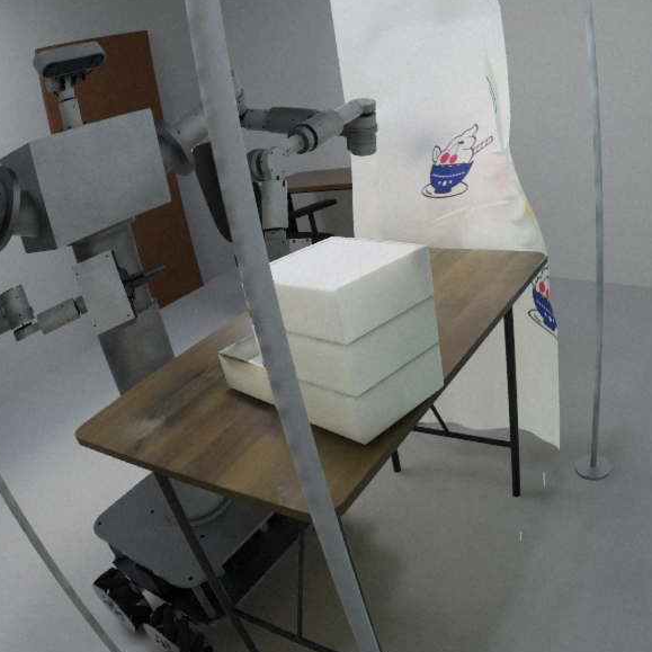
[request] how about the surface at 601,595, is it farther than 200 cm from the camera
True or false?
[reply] false
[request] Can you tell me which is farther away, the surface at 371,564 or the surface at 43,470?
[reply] Measured from the camera, the farther of the surface at 371,564 and the surface at 43,470 is the surface at 43,470.
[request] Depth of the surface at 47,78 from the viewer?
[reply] Along the camera's viewing axis, the surface at 47,78 is 98.8 cm out.
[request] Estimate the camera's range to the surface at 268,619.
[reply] In this image, the depth of the surface at 268,619 is roughly 137.2 cm.
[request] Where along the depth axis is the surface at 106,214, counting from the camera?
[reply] The camera sees the surface at 106,214 at a depth of 109.7 cm.
